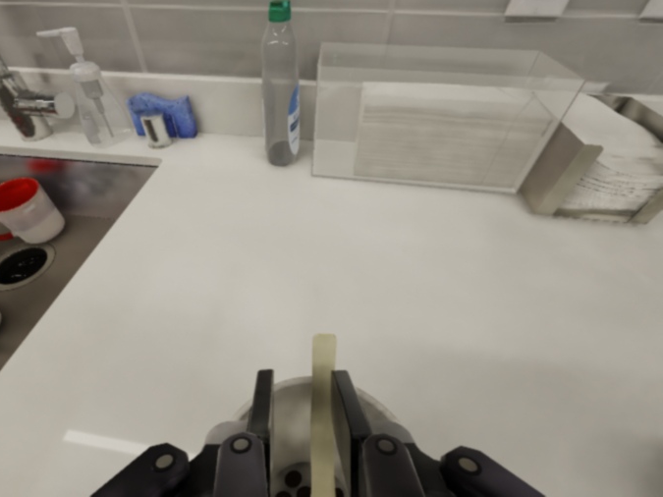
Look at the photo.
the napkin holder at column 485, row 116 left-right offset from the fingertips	right: 25 centimeters
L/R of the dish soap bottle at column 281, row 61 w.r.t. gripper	left
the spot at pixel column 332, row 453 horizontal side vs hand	right
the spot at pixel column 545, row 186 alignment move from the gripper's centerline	right: 33 centimeters, up: 10 centimeters
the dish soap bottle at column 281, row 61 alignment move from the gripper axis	left: 1 centimeter, up: 26 centimeters
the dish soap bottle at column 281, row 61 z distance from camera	41 centimeters
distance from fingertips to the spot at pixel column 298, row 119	43 centimeters
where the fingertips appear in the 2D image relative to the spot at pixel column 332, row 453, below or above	above
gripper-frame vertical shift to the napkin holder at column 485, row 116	up: 19 centimeters
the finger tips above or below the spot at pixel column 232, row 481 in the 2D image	above
